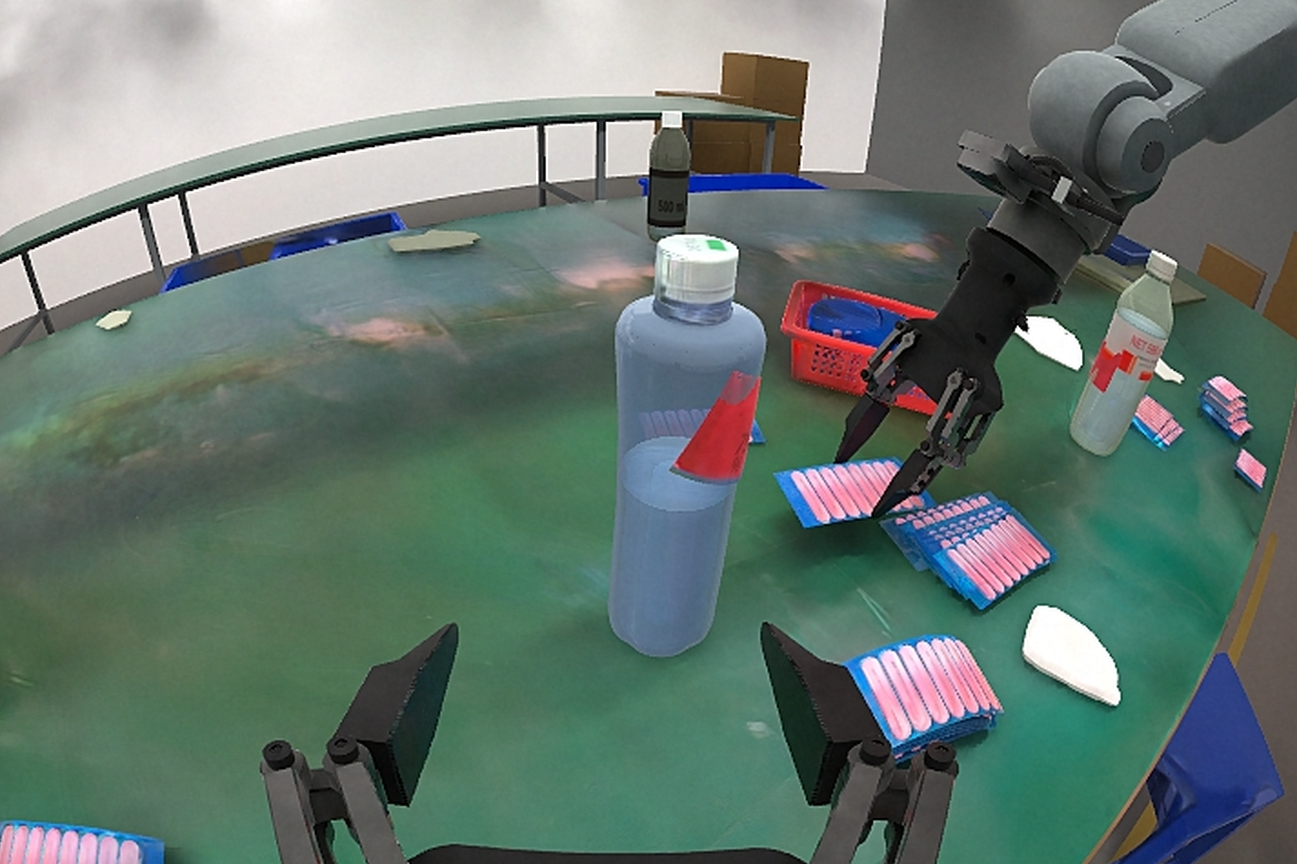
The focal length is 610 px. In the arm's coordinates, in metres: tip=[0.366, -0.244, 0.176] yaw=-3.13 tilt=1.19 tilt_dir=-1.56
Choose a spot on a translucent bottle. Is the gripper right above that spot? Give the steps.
Translucent bottle: at (683, 455)
Where the gripper would land: (604, 804)
Error right in the picture ≈ 0.030 m
Error up in the picture ≈ 0.089 m
Picture right, in the arm's axes = (cos(yaw), sin(yaw)) = (cos(-3.13), sin(-3.13)) = (-1.000, -0.012)
Picture up, in the arm's axes = (-sin(yaw), cos(yaw)) = (0.012, -1.000)
Move = error right × picture right + error up × picture up = 0.030 × (-1.000, -0.012) + 0.089 × (0.012, -1.000) = (-0.029, -0.089) m
Goal = tip + move = (0.366, -0.244) + (-0.029, -0.089) = (0.337, -0.333) m
Distance to move = √((-0.029)² + (-0.089)²) = 0.094 m
Lined up (within 0.02 m)? 0.094 ≥ 0.02, so no
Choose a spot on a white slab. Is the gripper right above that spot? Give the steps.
White slab: at (1068, 652)
Where the gripper would land: (604, 804)
Error right in the picture ≈ 0.317 m
Error up in the picture ≈ 0.064 m
Picture right, in the arm's axes = (cos(yaw), sin(yaw)) = (cos(-3.13), sin(-3.13)) = (-1.000, -0.012)
Picture up, in the arm's axes = (-sin(yaw), cos(yaw)) = (0.012, -1.000)
Move = error right × picture right + error up × picture up = 0.317 × (-1.000, -0.012) + 0.064 × (0.012, -1.000) = (-0.316, -0.068) m
Goal = tip + move = (0.366, -0.244) + (-0.316, -0.068) = (0.050, -0.312) m
Distance to move = √((-0.316)² + (-0.068)²) = 0.323 m
Lined up (within 0.02 m)? 0.323 ≥ 0.02, so no
